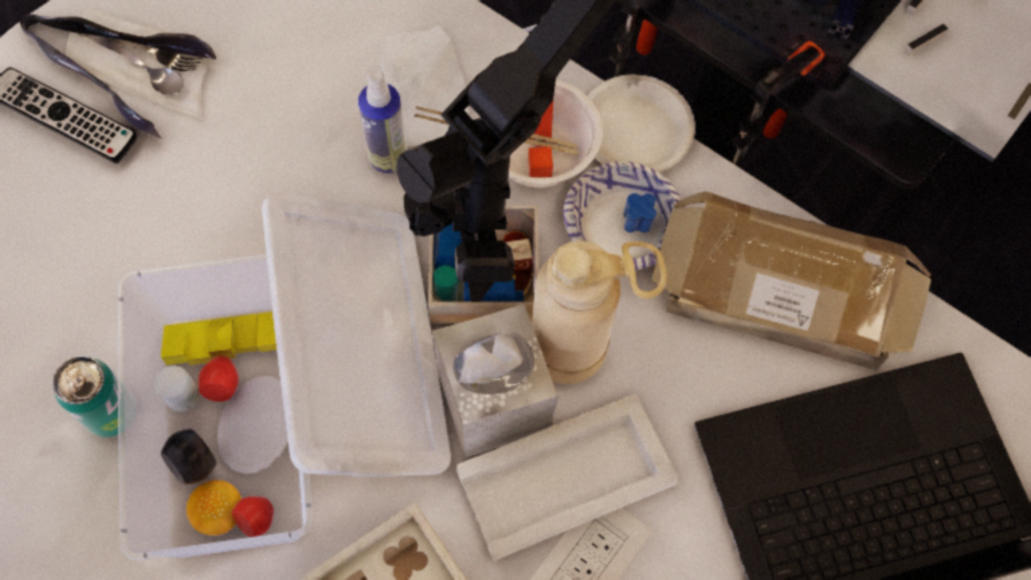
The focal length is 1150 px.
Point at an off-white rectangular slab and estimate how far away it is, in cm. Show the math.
Location: (577, 474)
Opposite edges: (474, 513), (657, 436)
Apparent size = √((657 − 474)² + (513 − 436)²) = 199 px
True size ≈ 22.7 cm
Distance = focal length × true size / apparent size = 1150 × 22.7 / 199 = 131.2 cm
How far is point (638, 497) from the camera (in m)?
1.306
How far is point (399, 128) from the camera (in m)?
1.405
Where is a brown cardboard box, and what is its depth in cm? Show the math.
Location: (815, 292)
Opposite edges: (662, 244), (922, 316)
Apparent size = √((922 − 662)² + (316 − 244)²) = 270 px
True size ≈ 31.6 cm
Distance = focal length × true size / apparent size = 1150 × 31.6 / 270 = 134.6 cm
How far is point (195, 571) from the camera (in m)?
1.284
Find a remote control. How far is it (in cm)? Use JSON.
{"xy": [73, 125], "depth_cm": 147.9}
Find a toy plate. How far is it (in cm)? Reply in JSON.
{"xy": [247, 453], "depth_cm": 130.8}
